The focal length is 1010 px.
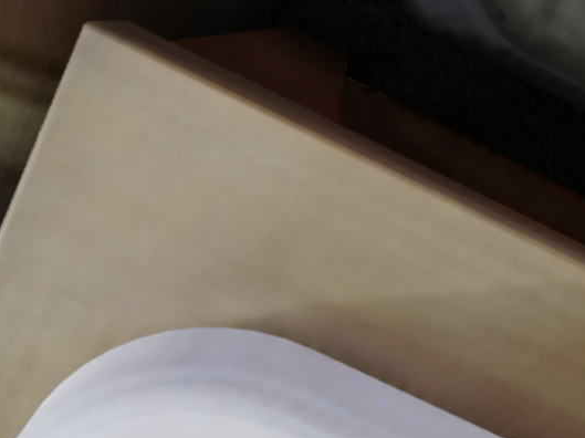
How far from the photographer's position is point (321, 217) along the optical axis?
0.217m

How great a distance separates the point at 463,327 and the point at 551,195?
477mm

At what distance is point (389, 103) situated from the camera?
670mm

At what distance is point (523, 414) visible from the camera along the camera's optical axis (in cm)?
22.3

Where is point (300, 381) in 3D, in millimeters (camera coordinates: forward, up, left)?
(192, -31, -1)

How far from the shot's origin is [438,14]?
424 millimetres

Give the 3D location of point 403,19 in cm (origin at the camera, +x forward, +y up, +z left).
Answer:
(80.9, 15.8, -8.8)

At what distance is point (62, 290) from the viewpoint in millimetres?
224

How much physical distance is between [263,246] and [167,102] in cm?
3.6

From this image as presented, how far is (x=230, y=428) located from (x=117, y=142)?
2.75 inches

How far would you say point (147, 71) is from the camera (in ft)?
0.701

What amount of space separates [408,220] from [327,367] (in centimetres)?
3.7

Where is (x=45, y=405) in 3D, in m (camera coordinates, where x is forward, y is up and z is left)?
(0.203, -0.037, 0.049)

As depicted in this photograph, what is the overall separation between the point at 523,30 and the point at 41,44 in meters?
0.116

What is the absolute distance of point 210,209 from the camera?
218mm

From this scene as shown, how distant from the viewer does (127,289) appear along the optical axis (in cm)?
22.3

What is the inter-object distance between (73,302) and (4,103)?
0.178ft

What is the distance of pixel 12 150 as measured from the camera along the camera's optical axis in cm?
25.3
